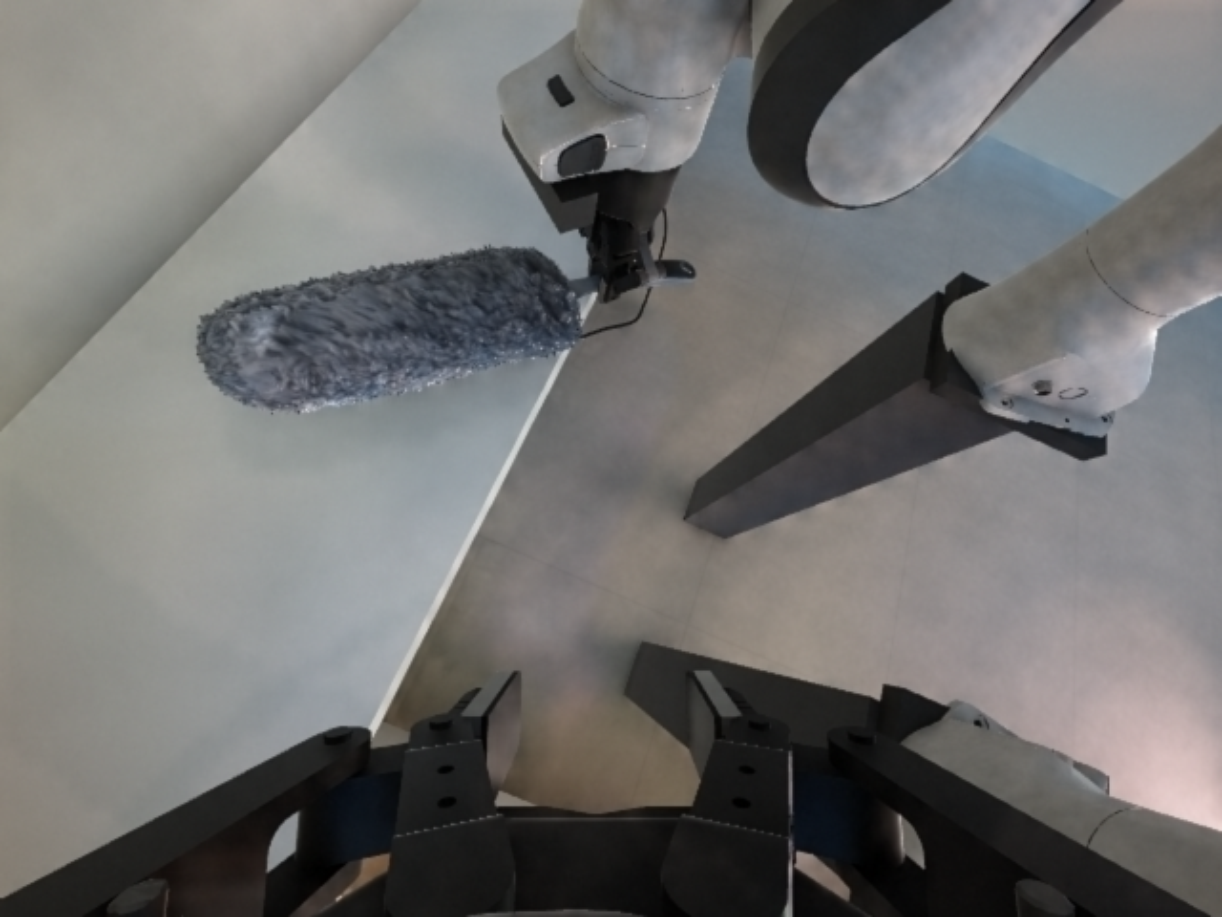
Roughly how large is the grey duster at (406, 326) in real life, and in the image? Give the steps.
Physical span: about 31.3 cm
Edges: (204, 365), (597, 291)
Span in pixels = sqrt((597 - 204)^2 + (365 - 291)^2) = 400 px
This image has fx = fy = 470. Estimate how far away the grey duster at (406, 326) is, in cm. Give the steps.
Distance from the camera = focal length * physical span / span in pixels = 470 * 31.3 / 400 = 36.8 cm
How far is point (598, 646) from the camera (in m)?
1.255
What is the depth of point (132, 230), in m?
0.434
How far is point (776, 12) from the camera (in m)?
0.194
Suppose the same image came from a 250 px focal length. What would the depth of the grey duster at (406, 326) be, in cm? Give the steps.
Distance from the camera = focal length * physical span / span in pixels = 250 * 31.3 / 400 = 19.6 cm
